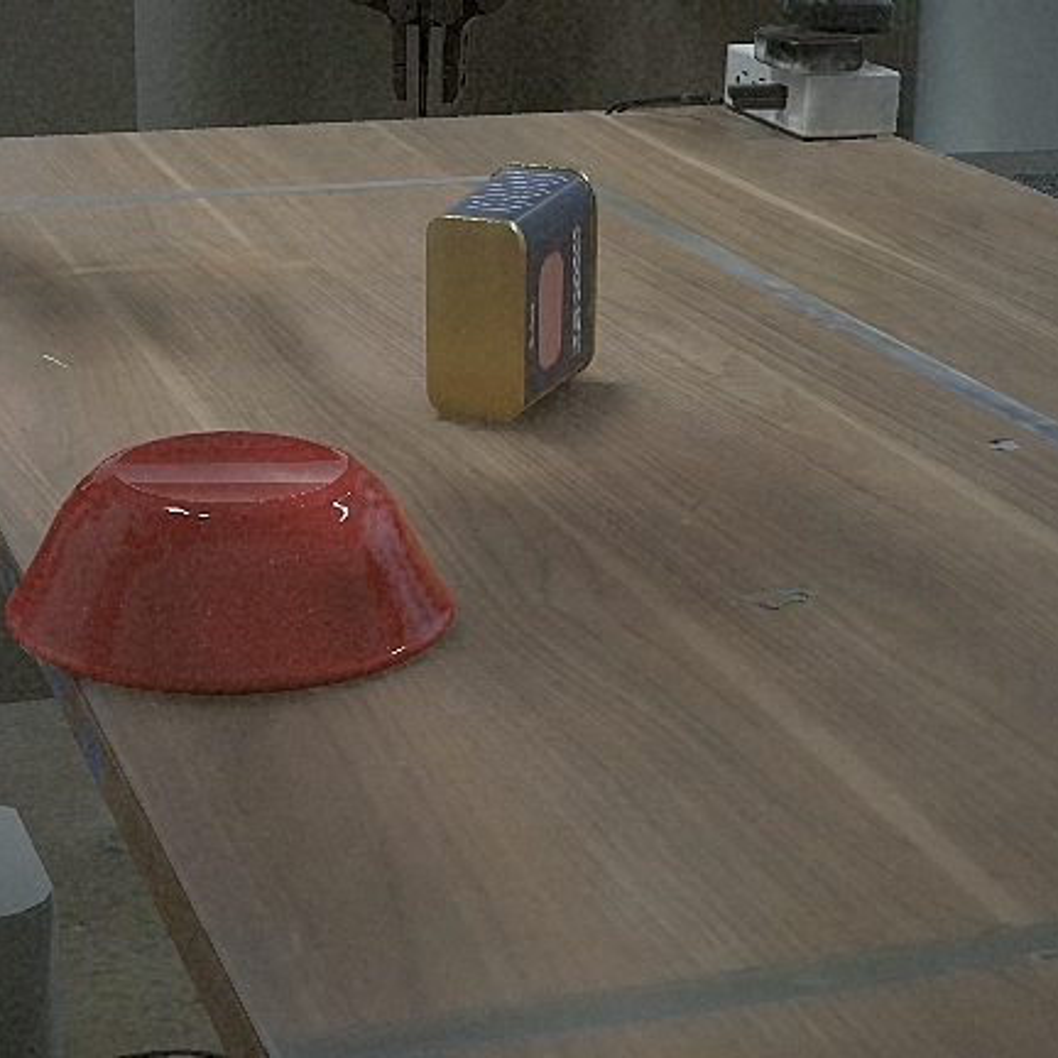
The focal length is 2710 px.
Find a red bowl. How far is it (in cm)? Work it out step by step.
Pixel: (265, 535)
Endpoints: (29, 563), (433, 563)
Span in pixels = 433 - 29 = 404 px
True span ≈ 14.3 cm
Distance = focal length · true span / span in pixels = 2710 · 14.3 / 404 = 95.9 cm
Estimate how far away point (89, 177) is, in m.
1.736
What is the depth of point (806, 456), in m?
1.169
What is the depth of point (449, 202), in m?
1.669
